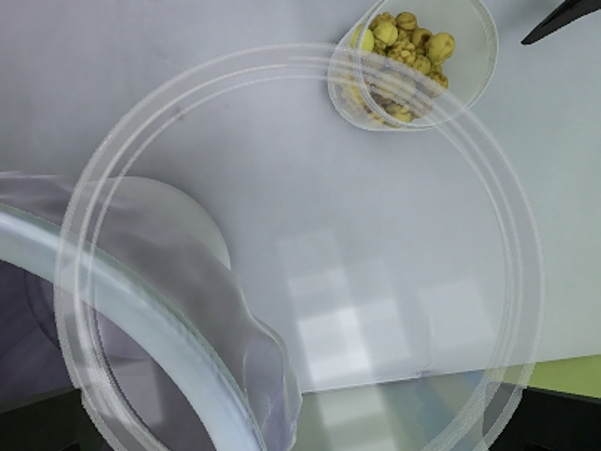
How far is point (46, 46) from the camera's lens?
38.0 centimetres

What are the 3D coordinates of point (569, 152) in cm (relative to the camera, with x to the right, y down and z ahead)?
(25.1, -7.1, 45.5)

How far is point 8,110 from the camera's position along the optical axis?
1.273 feet

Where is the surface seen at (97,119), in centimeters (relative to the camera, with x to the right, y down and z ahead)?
(-19.8, -10.3, 39.9)

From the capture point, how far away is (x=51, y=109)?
1.287ft

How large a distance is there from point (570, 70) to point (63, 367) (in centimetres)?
55.1

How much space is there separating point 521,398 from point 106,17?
1.409 feet

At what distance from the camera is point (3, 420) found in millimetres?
56

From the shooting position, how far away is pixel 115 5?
38.0cm

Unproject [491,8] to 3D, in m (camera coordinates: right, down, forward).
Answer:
(0.167, -0.196, 0.419)

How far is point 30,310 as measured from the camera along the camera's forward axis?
1.270 ft

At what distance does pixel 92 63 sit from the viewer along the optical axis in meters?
0.388

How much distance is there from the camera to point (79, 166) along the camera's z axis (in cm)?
40.7

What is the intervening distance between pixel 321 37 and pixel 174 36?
0.136m

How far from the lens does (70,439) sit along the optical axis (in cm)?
7.6
